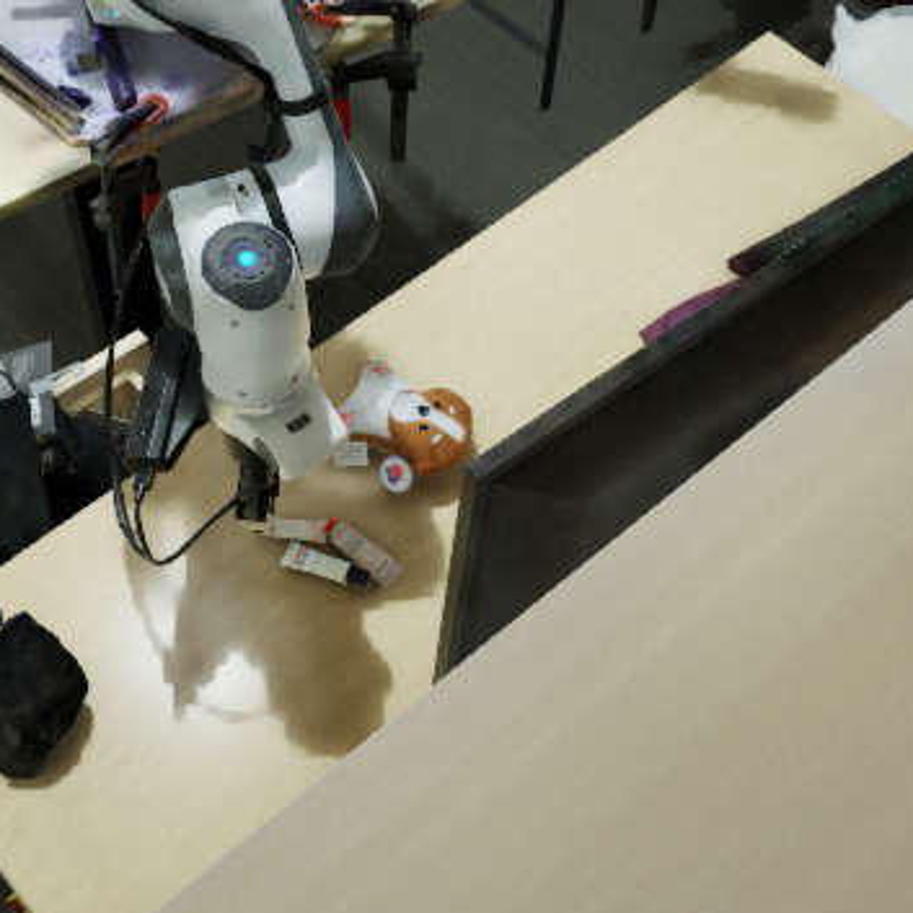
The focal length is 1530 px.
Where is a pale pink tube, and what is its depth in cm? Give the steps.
Position in the image: (365, 554)
Opposite edges: (336, 525), (395, 579)
Apparent size = √((395 - 336)² + (579 - 525)²) = 80 px
Actual size ≈ 7.3 cm
Distance from the camera = focal length × actual size / apparent size = 1530 × 7.3 / 80 = 139.6 cm
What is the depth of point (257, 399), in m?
1.18
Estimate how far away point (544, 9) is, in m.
2.87
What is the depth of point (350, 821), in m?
0.50
